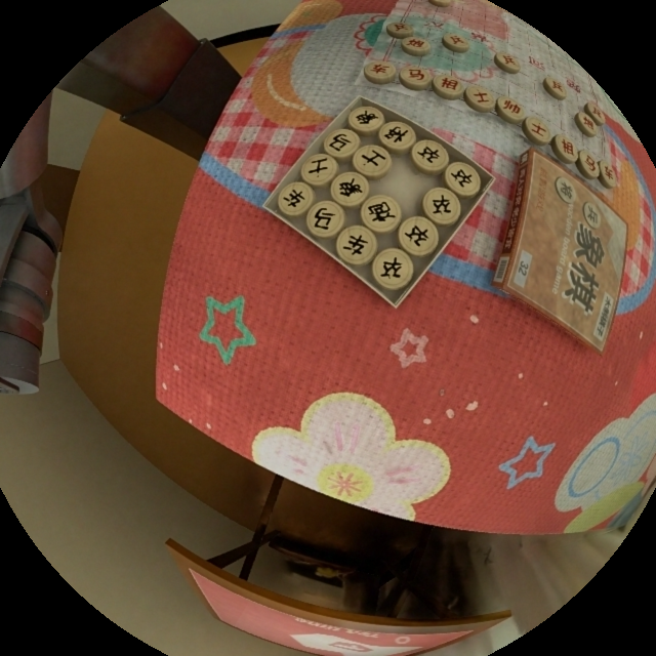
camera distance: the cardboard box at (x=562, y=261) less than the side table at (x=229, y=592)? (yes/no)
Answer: yes
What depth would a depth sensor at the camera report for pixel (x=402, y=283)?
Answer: about 15.8 cm
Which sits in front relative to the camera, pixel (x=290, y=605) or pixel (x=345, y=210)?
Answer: pixel (x=345, y=210)
